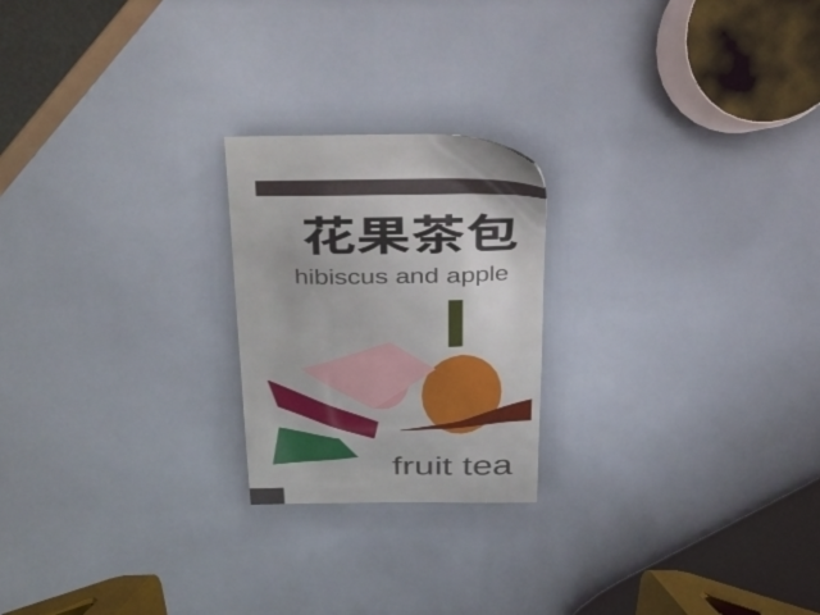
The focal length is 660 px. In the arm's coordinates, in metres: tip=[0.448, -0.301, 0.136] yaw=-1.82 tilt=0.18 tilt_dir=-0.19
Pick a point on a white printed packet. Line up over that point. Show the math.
White printed packet: pixel (376, 272)
Spot straight below the gripper: (408, 417)
Gap right in the image: about -0.007 m
Gap up in the image: about 0.034 m
Image right, in the arm's axes = (cos(yaw), sin(yaw)) = (cos(-1.82), sin(-1.82)) = (-0.247, -0.969)
Image up, in the arm's axes = (-sin(yaw), cos(yaw)) = (0.969, -0.247)
Move = gap right * image right + gap up * image up = -0.007 * (-0.247, -0.969) + 0.034 * (0.969, -0.247) = (0.035, -0.002) m
Target = tip + move = (0.448, -0.301) + (0.035, -0.002) = (0.483, -0.303) m
Distance to move = sqrt(0.035^2 + (-0.002)^2) = 0.035 m
Lined up already (within 0.02 m)? 0.035 >= 0.02, so no
